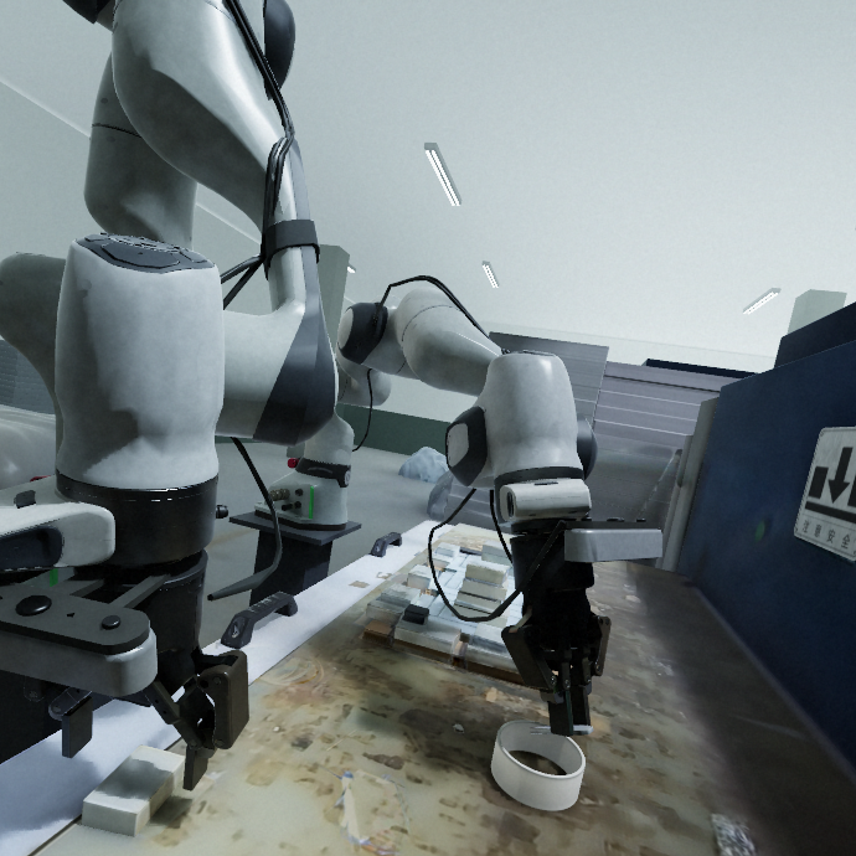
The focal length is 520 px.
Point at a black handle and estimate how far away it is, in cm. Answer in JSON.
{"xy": [246, 620], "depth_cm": 65.4}
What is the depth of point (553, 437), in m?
0.486
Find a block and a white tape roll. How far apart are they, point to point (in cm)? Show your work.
Block: pixel (123, 792), depth ≈ 36.3 cm
White tape roll: pixel (550, 799), depth ≈ 44.1 cm
Offset in the image plane ≈ 32.4 cm
Depth offset = 44.1 - 36.3 = 7.8 cm
Distance = √(offset in the image plane² + depth offset²) = √(32.4² + 7.8²) = 33.3 cm
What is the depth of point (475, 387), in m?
0.740
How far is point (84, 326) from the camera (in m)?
0.259
